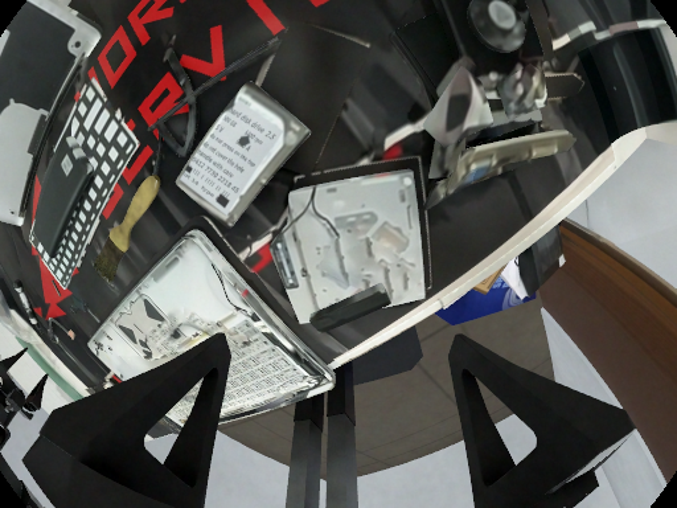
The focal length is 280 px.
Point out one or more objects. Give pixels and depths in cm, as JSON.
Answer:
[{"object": "silver optical drive", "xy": [321, 240], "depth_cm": 23.4}, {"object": "silver hard drive", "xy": [243, 138], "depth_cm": 19.6}, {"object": "dark grey power bank", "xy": [64, 205], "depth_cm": 20.6}, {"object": "computer component", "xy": [513, 77], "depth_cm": 14.3}]

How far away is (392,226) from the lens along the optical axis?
22.9 centimetres

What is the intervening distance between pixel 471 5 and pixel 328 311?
0.919ft

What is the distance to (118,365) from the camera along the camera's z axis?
0.320m

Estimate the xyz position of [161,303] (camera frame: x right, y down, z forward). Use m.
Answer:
(-0.196, 0.055, 0.261)

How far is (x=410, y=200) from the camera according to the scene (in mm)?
219

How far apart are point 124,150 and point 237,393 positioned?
0.324 meters

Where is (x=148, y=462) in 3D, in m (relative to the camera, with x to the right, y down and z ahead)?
(-0.049, 0.054, 0.045)

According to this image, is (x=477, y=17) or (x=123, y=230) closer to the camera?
(x=477, y=17)

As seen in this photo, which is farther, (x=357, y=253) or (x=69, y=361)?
(x=69, y=361)

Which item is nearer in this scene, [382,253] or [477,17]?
[477,17]

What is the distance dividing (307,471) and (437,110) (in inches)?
26.89

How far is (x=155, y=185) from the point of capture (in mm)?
210

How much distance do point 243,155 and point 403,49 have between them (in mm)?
148

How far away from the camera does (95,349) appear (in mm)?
303

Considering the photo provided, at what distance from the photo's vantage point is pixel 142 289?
0.253m

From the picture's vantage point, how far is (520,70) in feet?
0.463

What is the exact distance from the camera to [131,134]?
7.63 inches
